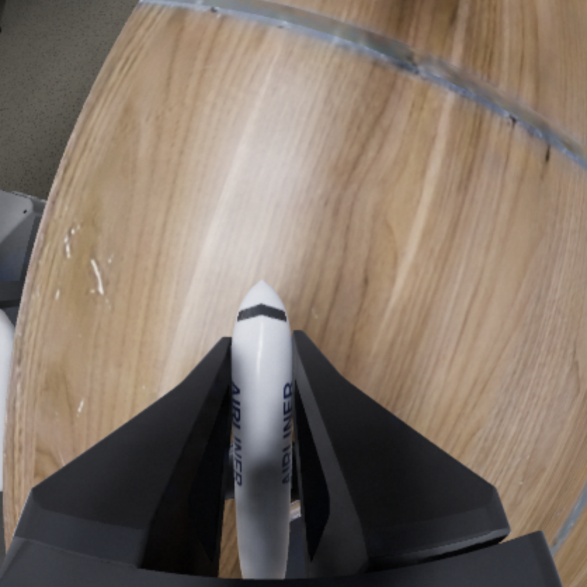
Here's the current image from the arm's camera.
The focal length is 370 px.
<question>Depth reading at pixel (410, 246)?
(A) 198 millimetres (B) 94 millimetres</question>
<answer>(A) 198 millimetres</answer>
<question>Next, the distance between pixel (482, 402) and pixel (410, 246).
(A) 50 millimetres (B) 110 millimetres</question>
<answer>(B) 110 millimetres</answer>
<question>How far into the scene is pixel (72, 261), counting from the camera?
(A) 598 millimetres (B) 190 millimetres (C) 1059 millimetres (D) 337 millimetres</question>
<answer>(B) 190 millimetres</answer>
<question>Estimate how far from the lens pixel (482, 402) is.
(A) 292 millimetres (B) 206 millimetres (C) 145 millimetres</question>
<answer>(B) 206 millimetres</answer>
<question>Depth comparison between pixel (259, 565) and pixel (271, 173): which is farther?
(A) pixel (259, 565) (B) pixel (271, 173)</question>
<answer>(B) pixel (271, 173)</answer>
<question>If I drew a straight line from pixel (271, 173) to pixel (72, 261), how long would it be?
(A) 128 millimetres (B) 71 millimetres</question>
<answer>(A) 128 millimetres</answer>
